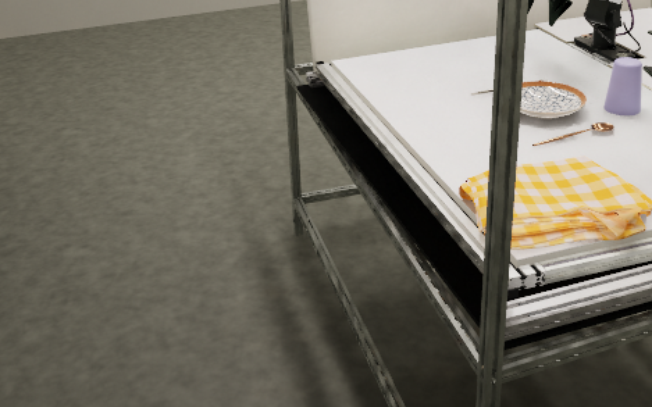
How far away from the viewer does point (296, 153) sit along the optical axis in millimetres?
2807

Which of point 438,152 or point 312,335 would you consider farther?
point 312,335

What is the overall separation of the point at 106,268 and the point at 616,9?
1.835 m

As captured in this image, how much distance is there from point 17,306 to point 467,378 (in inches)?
56.59

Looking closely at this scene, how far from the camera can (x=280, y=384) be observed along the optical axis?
7.630 ft

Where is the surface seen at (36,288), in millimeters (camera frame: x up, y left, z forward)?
(-282, 970, 2742)

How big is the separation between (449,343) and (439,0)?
40.50 inches

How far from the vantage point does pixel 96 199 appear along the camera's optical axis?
324.5 cm

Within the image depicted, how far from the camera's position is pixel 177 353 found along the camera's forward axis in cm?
244.5

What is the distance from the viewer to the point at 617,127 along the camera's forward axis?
6.322 feet

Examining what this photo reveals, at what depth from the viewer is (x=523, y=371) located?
1426mm

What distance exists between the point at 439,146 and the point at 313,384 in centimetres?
82.8

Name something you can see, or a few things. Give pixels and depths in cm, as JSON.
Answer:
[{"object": "white patterned bowl", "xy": [544, 93], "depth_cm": 207.4}, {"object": "purple cup", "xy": [626, 70], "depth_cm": 192.9}]

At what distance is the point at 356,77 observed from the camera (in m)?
2.255

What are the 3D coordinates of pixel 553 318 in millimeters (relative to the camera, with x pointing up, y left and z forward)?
(-192, -384, 1425)

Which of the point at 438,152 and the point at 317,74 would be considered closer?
the point at 438,152

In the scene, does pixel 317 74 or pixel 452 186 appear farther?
pixel 317 74

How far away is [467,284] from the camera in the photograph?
156.2 cm
